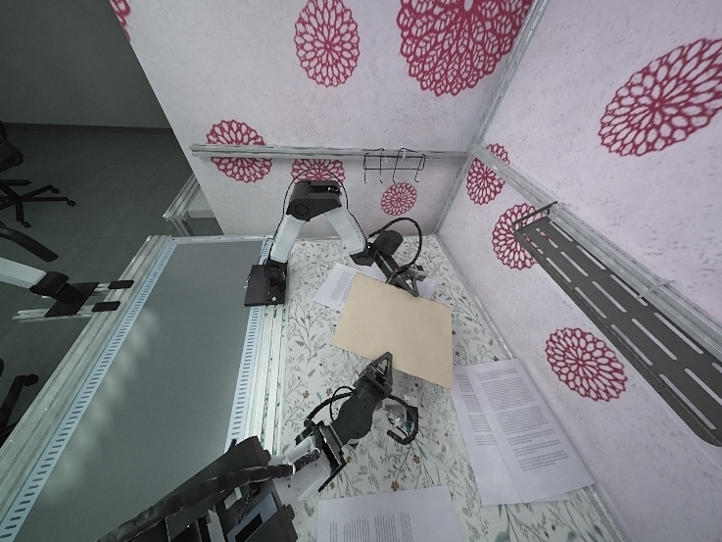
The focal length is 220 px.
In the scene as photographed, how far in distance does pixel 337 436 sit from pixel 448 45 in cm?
98.9

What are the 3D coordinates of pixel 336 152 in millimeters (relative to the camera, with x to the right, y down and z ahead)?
(-90, -420, 763)

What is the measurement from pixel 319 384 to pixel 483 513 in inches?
18.01

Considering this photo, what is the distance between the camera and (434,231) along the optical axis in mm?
1152

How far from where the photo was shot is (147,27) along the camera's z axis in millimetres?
504

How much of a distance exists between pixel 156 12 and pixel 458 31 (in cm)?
76.5

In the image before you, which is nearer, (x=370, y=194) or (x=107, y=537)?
(x=107, y=537)

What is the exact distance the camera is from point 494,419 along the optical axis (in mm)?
608

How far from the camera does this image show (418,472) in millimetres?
523

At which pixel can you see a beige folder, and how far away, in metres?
(393,315), 0.606 metres

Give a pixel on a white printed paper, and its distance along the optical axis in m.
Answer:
(502, 388), 0.664 m

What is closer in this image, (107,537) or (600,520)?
(107,537)

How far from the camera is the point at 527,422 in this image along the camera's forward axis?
61.3cm

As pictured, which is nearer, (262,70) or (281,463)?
(281,463)

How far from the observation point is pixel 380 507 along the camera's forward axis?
1.569 ft

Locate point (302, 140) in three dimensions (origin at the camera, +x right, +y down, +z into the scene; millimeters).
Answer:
(-208, -454, 747)

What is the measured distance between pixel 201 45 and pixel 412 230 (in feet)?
3.263

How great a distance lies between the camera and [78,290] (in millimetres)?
698

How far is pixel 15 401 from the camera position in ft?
3.356
